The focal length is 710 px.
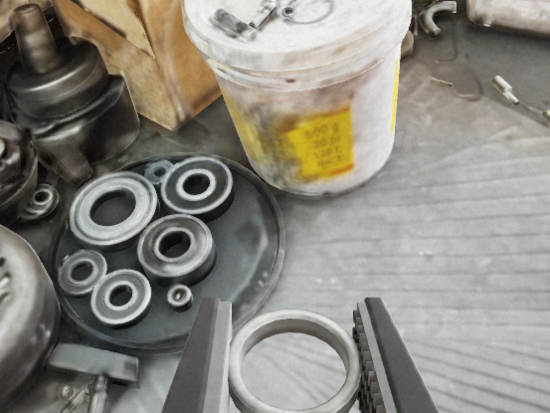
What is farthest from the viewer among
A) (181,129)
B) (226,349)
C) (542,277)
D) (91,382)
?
(181,129)

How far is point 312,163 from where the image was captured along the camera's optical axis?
37.5 cm

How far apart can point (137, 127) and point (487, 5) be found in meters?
0.241

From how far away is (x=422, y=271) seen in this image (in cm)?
36.9

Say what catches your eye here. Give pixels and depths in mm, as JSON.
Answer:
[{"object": "silver bearing ring", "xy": [237, 385], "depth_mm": 162}, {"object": "dark grey machine component", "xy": [85, 126], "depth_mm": 403}]

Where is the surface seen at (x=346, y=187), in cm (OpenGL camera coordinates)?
(4.0, 1.1, -39.7)

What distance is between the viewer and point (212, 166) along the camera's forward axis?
15.73 inches

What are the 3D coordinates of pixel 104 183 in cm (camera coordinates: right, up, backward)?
(-9.5, 1.3, -39.6)

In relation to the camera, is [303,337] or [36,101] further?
[36,101]

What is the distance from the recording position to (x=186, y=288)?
1.169 ft

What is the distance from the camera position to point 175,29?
39.1 cm

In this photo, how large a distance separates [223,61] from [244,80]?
1.3cm

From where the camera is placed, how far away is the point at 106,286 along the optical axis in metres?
0.358

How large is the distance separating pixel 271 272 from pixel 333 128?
0.080 metres

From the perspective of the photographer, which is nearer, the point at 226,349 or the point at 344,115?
the point at 226,349

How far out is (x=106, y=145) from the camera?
0.417 meters

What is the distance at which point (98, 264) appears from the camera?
14.53 inches
